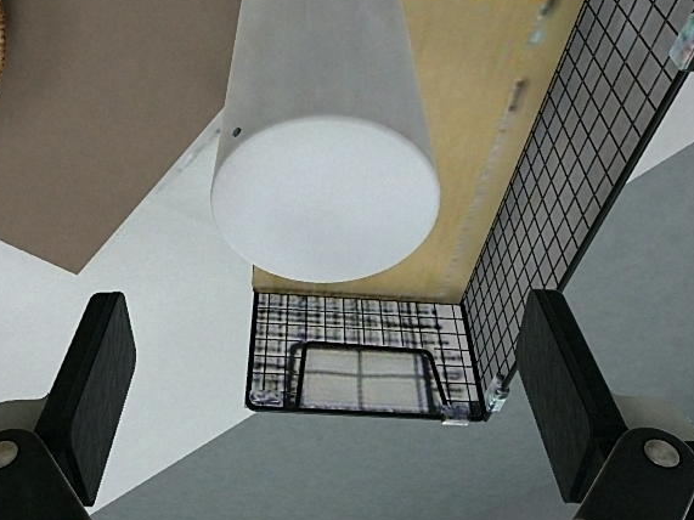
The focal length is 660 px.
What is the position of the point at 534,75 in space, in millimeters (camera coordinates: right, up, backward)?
(100, 99, -353)

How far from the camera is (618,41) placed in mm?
309

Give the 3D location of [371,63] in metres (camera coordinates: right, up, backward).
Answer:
(0.006, 0.052, -0.173)

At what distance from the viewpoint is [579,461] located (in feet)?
0.385

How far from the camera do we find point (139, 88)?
524 millimetres

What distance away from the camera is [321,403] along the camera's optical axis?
437mm

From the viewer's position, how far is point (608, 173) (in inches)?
12.18

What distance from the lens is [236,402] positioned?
0.895 m

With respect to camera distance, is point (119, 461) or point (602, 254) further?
point (602, 254)

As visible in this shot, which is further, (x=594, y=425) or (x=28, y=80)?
(x=28, y=80)

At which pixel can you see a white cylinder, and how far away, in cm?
(317, 67), 16.6 cm

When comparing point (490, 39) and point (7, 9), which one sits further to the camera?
point (7, 9)

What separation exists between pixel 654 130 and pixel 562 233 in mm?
97

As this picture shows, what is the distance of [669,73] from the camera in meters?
0.266

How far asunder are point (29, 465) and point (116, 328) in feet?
0.127

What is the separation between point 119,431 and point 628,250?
4.691 feet

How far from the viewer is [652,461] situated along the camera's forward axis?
0.103 m

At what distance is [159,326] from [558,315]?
0.686 m
